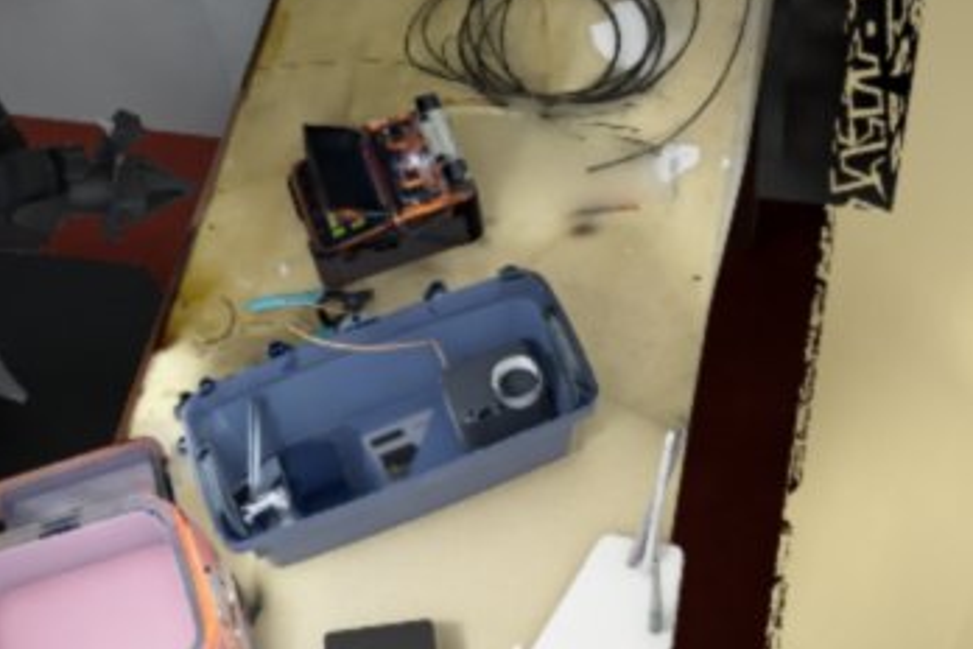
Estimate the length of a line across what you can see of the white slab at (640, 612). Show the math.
Real size: about 10.6 cm
Endpoints: (582, 570), (673, 635)
Size in pixels = sqrt((673 - 582)^2 + (635 - 570)^2) = 112 px
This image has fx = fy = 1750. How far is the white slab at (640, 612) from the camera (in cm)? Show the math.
Depth = focal length * real size / size in pixels = 1750 * 10.6 / 112 = 165.6 cm
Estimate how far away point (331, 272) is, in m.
1.918
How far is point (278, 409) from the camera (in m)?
1.800
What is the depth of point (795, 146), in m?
2.665
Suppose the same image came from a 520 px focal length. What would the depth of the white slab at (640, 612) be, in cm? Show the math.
Depth = focal length * real size / size in pixels = 520 * 10.6 / 112 = 49.2 cm
